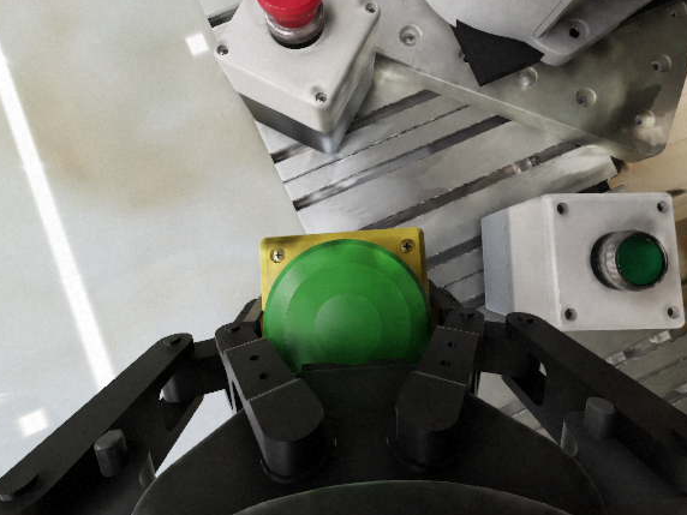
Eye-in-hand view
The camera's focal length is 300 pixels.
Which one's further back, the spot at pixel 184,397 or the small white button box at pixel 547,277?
Between the spot at pixel 184,397 and the small white button box at pixel 547,277, the object deeper in the scene is the small white button box at pixel 547,277.
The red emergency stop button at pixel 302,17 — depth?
Along the camera's viewing axis, the red emergency stop button at pixel 302,17 is 13.3 centimeters out.
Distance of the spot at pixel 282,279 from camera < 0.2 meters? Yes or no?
yes
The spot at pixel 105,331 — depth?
The distance between the lens and the spot at pixel 105,331 is 21.9 centimeters.
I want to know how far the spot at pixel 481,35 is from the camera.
From the viewpoint of this photo, the spot at pixel 481,35 is 19.7 centimeters away.
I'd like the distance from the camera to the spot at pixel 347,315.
The z-distance from the camera to the spot at pixel 347,315 is 9.8 centimeters.
